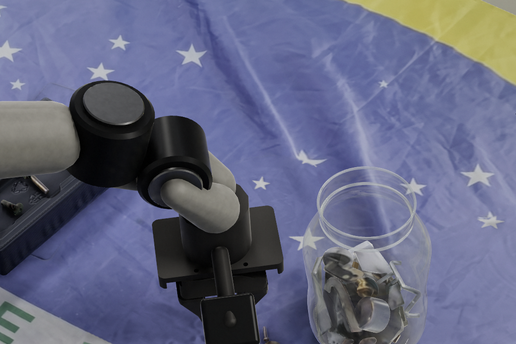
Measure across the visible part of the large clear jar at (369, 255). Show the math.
Actual size ≈ 10.3 cm
Edge pixels: (302, 255), (431, 255)
Apparent size = 431 − 302 = 129 px
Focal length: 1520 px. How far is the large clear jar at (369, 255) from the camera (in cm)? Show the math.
Depth = focal length × actual size ÷ apparent size = 1520 × 10.3 ÷ 129 = 121.4 cm
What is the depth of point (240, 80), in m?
1.54
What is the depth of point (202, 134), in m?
1.18
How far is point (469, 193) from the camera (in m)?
1.43
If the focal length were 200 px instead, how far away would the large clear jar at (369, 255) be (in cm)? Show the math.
Depth = focal length × actual size ÷ apparent size = 200 × 10.3 ÷ 129 = 16.0 cm
